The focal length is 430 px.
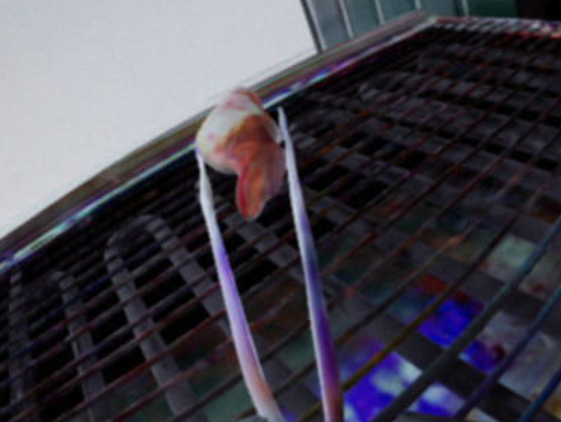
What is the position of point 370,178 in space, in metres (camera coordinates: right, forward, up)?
(0.048, 0.223, 0.017)

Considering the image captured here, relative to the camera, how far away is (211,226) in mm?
163

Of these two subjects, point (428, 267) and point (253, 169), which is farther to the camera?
point (253, 169)

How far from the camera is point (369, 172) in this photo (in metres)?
0.274

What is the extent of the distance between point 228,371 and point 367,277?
250 mm

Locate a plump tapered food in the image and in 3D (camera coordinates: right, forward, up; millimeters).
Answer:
[240, 134], at (-23, 236, 43)

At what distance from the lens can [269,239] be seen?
238 millimetres

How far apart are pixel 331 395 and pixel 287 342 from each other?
0.071 meters

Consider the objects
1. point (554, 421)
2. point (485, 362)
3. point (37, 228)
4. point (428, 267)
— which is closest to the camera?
point (554, 421)

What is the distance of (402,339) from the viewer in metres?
0.138

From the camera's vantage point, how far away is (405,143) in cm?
28.6

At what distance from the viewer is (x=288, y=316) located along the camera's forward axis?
0.402 m

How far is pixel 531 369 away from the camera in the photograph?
10.46 inches

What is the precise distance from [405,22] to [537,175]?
0.340 meters

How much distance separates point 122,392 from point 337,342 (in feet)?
1.075

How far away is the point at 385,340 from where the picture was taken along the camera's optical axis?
0.536 ft

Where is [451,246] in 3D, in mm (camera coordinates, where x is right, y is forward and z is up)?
(69, 164, -15)
